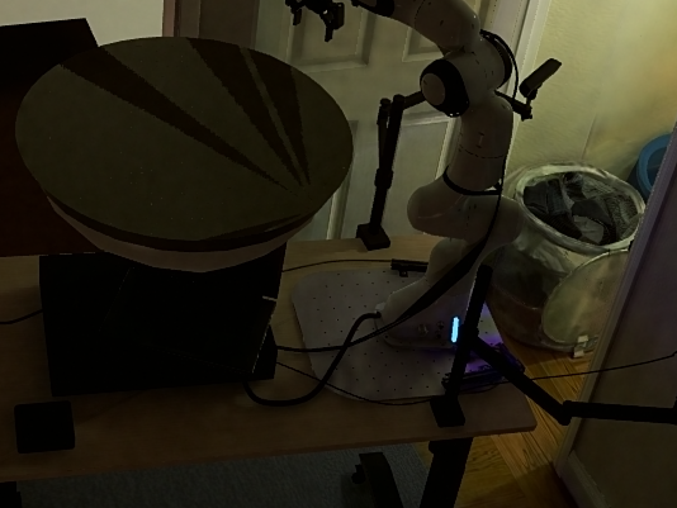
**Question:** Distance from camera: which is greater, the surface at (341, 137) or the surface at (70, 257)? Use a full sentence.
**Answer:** Ranking the surface at (341, 137) and the surface at (70, 257) by depth, the farther comes out as the surface at (70, 257).

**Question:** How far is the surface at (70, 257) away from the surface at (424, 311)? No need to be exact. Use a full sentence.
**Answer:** Taking depth into account, the surface at (70, 257) and the surface at (424, 311) are 0.8 m apart.

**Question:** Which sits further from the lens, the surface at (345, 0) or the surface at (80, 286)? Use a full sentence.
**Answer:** Between the surface at (80, 286) and the surface at (345, 0), the object deeper in the scene is the surface at (345, 0).

